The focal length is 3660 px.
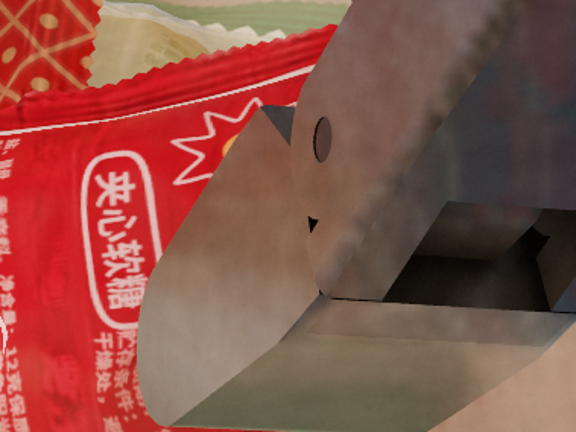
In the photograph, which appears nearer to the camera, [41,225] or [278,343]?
[278,343]

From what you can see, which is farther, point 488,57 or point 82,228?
point 82,228

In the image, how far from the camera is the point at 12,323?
19.60 inches

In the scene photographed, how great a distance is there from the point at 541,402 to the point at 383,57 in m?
0.180

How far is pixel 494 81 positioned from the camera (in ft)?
1.202

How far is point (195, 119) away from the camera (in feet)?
1.692

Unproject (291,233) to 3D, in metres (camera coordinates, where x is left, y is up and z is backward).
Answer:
(0.000, -0.002, -0.405)

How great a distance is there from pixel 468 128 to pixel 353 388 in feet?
0.201

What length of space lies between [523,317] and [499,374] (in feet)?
0.061

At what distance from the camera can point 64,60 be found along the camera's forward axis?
1.762ft

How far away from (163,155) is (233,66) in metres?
0.023

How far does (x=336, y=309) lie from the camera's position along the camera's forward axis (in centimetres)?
40.0

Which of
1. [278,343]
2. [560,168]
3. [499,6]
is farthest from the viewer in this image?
[278,343]

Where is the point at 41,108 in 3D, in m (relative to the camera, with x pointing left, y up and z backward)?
(0.036, 0.015, -0.529)

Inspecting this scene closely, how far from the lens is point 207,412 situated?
43.1 cm

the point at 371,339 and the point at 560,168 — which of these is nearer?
the point at 560,168

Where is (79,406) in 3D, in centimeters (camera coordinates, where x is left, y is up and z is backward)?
(2.8, -2.6, -49.5)

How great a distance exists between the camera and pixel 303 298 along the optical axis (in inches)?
15.79

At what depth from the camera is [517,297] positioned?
40.7cm

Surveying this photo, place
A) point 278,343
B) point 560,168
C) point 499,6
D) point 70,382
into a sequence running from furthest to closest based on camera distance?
point 70,382 > point 278,343 > point 560,168 > point 499,6

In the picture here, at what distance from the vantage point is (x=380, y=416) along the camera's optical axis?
0.438m
